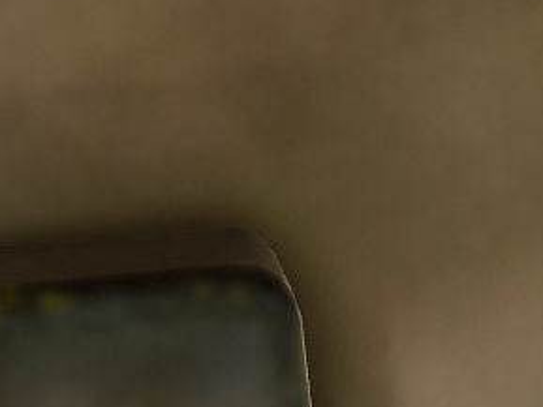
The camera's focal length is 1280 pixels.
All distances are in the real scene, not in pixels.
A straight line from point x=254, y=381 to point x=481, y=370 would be 3 centimetres long.
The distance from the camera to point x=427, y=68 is 11 centimetres.
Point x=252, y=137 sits 11 centimetres from the camera.
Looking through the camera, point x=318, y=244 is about 11 centimetres away.
